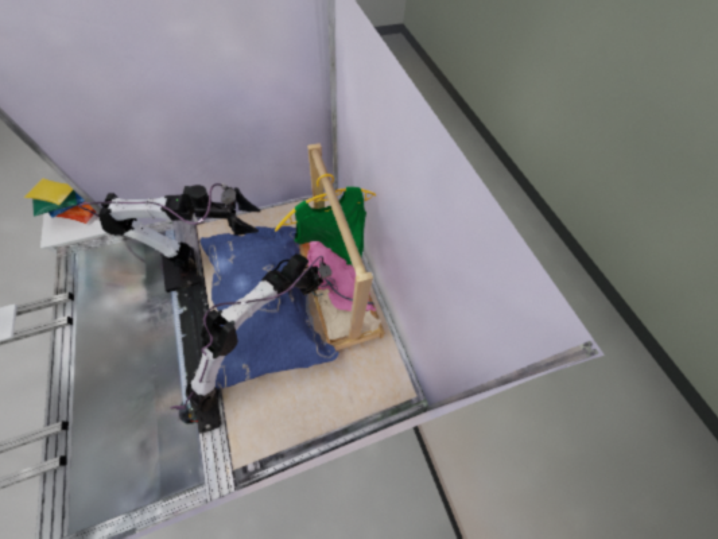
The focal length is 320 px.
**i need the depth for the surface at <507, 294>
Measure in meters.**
approximately 0.62 meters

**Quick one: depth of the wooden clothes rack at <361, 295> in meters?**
approximately 0.95 meters

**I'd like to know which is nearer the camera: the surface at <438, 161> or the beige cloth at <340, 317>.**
the surface at <438, 161>

